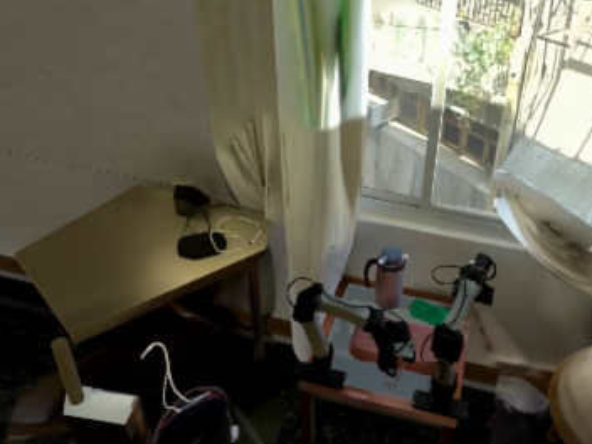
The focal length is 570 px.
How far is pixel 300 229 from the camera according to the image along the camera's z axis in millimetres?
2203

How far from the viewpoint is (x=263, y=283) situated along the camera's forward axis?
268.9 cm

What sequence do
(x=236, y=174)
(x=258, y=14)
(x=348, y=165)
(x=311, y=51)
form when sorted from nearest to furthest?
(x=311, y=51) < (x=258, y=14) < (x=348, y=165) < (x=236, y=174)

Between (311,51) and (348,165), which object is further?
(348,165)

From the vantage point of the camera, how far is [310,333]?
205.9 cm

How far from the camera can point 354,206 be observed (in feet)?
7.282

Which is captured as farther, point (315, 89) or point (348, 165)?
point (348, 165)

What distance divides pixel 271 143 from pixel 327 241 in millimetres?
435

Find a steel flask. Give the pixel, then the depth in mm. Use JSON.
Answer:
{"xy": [389, 288], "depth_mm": 2395}

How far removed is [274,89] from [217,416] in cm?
129.9

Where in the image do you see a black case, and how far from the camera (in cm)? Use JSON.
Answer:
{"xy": [199, 248], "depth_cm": 234.1}

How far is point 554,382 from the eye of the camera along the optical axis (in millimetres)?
2250

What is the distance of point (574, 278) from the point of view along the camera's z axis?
2077 mm

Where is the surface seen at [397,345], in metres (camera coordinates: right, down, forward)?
(0.366, 0.438, 2.061)

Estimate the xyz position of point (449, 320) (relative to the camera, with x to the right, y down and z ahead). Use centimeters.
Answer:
(48.7, 30.9, 179.5)

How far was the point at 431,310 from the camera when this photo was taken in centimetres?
245.2

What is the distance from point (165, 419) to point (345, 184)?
3.782 ft

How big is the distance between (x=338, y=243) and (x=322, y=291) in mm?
343

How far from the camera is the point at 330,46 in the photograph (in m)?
1.743
